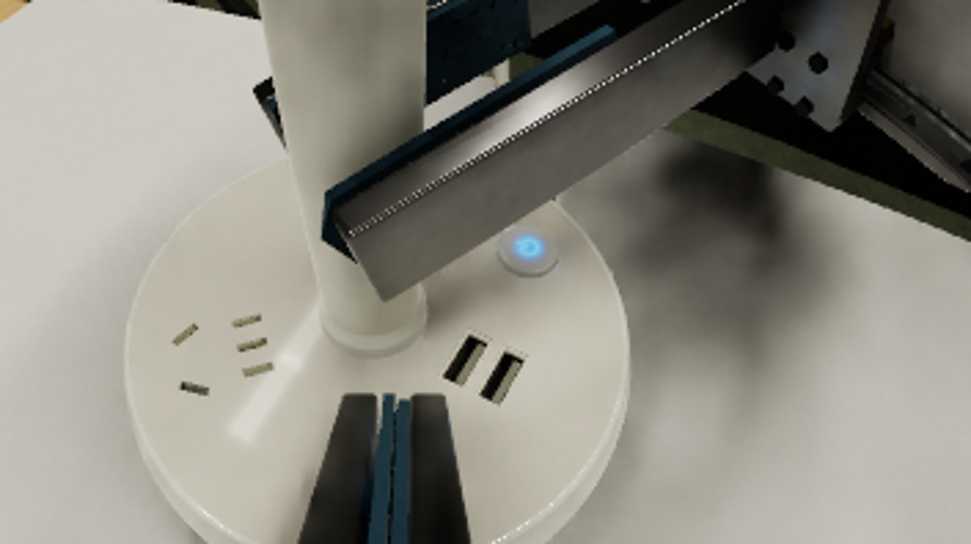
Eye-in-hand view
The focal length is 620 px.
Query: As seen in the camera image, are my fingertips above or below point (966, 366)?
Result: below
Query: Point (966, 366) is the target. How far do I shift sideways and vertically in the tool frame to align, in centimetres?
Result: 19.0 centimetres to the right and 2.0 centimetres down
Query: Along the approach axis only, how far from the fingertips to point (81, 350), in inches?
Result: 2.1 inches
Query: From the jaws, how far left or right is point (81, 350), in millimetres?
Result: 91 millimetres to the left
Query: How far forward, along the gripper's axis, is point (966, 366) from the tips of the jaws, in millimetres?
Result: 41 millimetres
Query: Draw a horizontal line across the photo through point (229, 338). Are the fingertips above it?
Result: no
